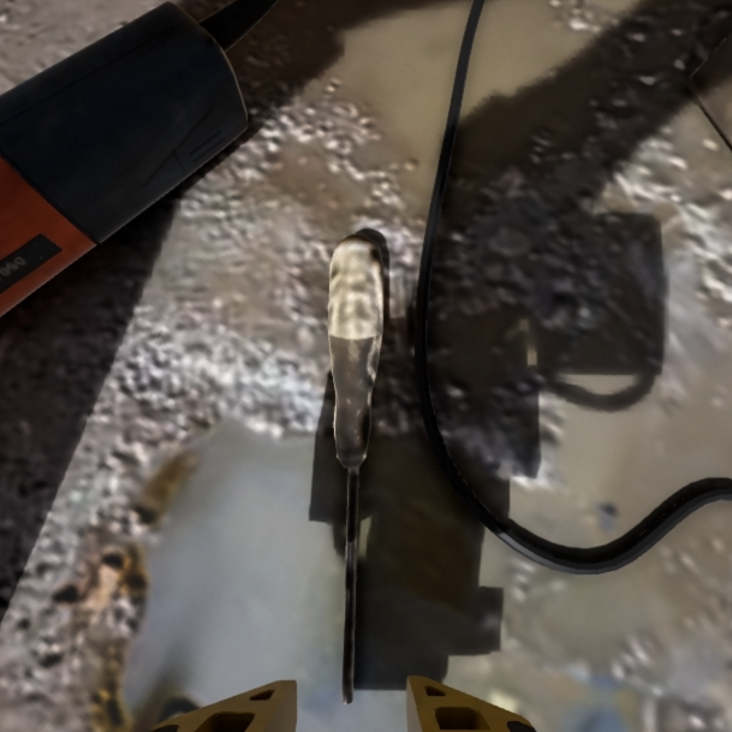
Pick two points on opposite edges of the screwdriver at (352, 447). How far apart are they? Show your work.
True span ≈ 20.3 cm
Opposite edges: (347, 704), (357, 234)
Span in pixels = √((357 - 347)² + (704 - 234)²) = 470 px
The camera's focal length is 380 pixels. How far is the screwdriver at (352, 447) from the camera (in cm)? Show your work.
Depth = focal length · true span / span in pixels = 380 · 20.3 / 470 = 16.4 cm
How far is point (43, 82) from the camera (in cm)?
15.6
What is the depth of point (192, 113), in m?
0.18
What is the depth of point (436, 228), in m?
0.20
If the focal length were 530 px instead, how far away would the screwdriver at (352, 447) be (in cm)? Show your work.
Depth = focal length · true span / span in pixels = 530 · 20.3 / 470 = 22.9 cm
